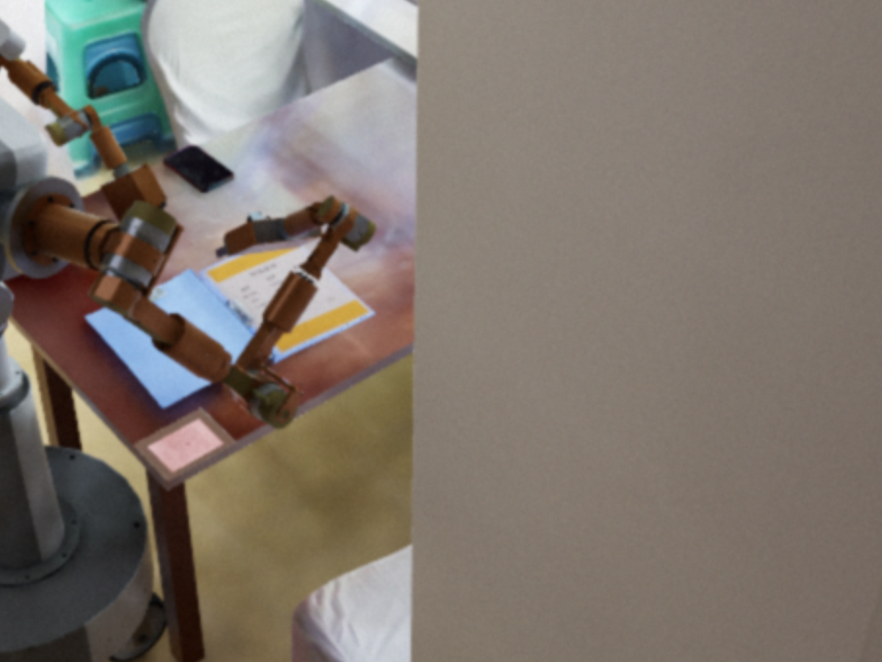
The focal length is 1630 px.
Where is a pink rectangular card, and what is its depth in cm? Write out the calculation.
Location: (187, 435)
Endpoints: (150, 463), (217, 425)
Size in the image = sqrt((217 - 150)^2 + (463 - 425)^2) = 77 px
Real size: about 14.3 cm
Depth = focal length * real size / size in the image = 1630 * 14.3 / 77 = 302.7 cm
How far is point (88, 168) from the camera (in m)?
4.812
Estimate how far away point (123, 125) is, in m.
4.795
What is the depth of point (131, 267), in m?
2.455
